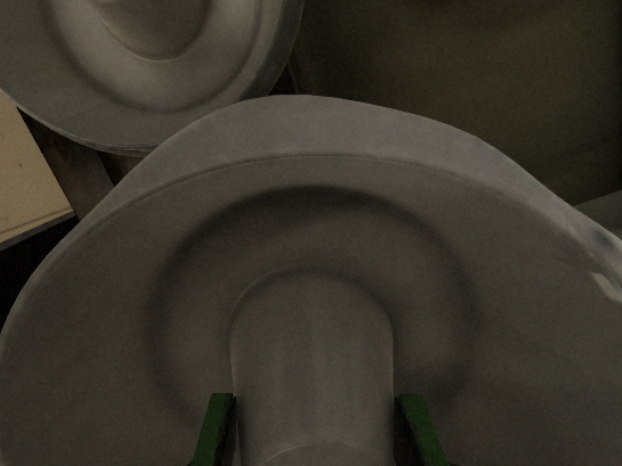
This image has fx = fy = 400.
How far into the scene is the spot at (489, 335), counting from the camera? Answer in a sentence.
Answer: I'd estimate 6.3 inches.
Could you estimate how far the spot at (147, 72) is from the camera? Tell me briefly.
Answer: Roughly 10.8 inches.
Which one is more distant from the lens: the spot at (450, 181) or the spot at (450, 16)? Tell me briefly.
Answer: The spot at (450, 16), by depth.
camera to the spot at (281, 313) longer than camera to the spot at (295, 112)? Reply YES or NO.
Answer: YES.
